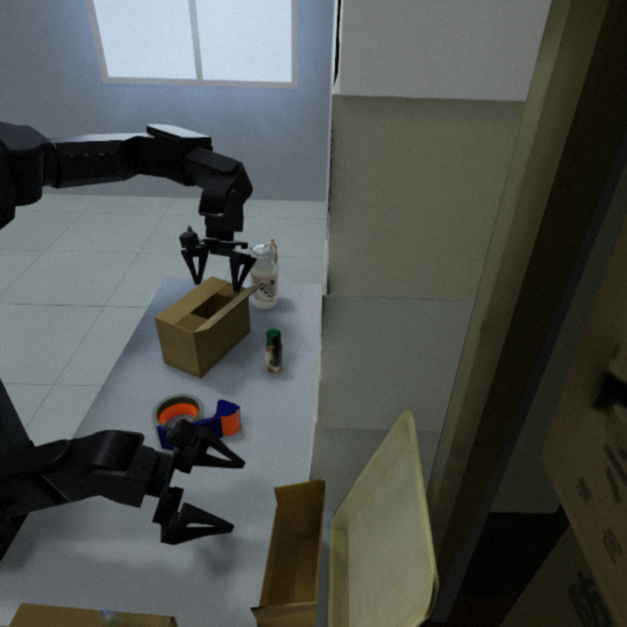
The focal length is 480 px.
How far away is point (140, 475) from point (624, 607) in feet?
1.68

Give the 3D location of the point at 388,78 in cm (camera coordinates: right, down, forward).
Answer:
(6.5, -20.4, 41.5)

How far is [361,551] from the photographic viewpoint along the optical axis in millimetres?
664

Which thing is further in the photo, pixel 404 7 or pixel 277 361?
pixel 277 361

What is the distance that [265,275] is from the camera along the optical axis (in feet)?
3.91

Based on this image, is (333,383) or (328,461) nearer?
(333,383)

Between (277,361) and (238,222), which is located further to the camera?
(277,361)

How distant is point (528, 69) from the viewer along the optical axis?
410 mm

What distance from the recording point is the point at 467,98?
1.388ft

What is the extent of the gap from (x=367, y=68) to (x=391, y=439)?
0.45 metres

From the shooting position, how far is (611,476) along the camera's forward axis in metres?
0.33

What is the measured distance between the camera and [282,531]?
0.73m

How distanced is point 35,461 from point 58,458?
36 mm

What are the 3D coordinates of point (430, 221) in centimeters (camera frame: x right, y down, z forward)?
(12.2, -9.5, 49.6)

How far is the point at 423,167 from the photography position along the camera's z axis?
0.46 m

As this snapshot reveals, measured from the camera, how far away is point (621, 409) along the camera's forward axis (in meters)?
0.32

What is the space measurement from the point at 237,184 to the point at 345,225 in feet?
1.68
